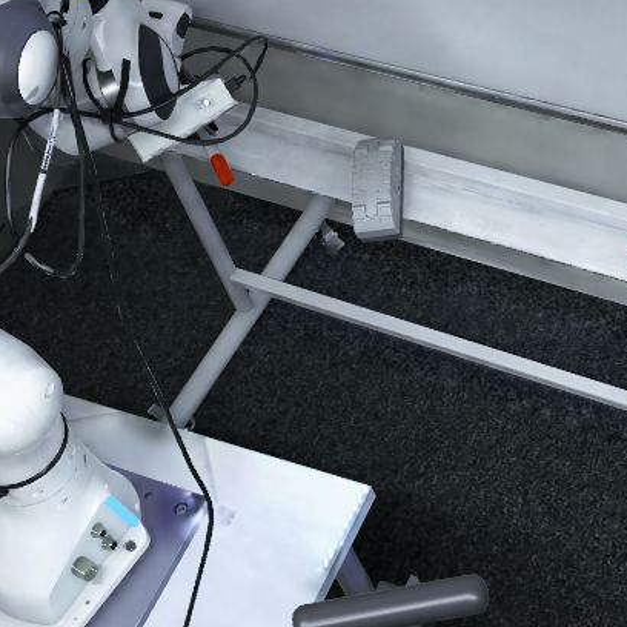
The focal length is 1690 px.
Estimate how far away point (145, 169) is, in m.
3.278
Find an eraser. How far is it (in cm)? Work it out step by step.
Pixel: (375, 203)
Endpoints: (378, 138), (378, 241)
Size in pixels = 241 - 138 = 103 px
Actual size ≈ 13.7 cm
Depth = focal length × actual size / size in pixels = 1690 × 13.7 / 103 = 224.8 cm
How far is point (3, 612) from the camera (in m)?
1.890
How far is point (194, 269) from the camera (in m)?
3.107
